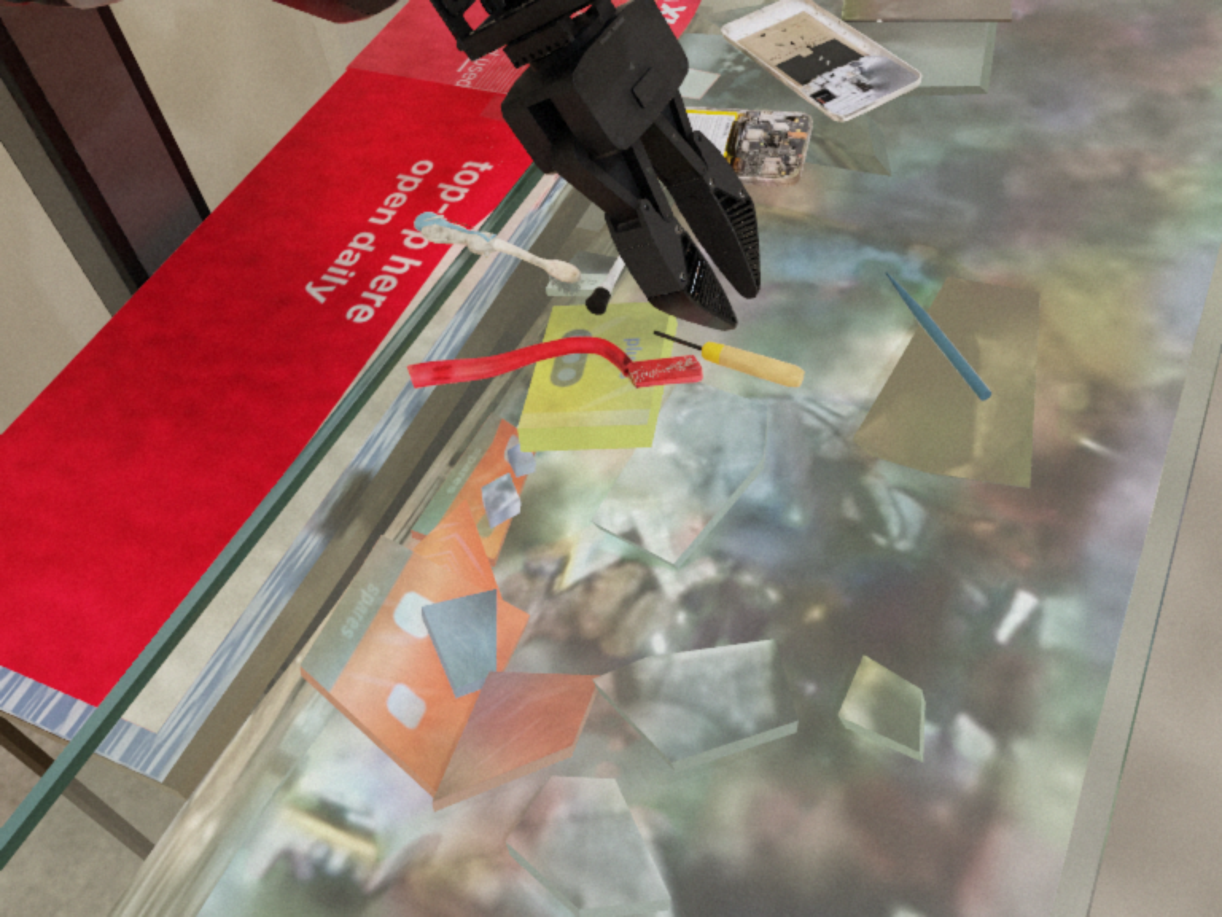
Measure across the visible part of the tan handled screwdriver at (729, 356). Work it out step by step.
Physical size ≈ 9.8 cm
Edges: (653, 333), (803, 379)
Size in the image = √((803 - 653)² + (379 - 333)²) = 157 px
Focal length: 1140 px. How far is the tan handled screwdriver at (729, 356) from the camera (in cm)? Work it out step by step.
Distance = focal length · physical size / size in the image = 1140 · 9.8 / 157 = 71.2 cm
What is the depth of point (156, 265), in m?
1.37
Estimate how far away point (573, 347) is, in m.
0.69
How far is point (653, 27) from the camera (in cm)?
56.2
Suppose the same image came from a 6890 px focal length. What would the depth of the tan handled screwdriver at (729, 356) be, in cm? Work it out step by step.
Distance = focal length · physical size / size in the image = 6890 · 9.8 / 157 = 430.1 cm
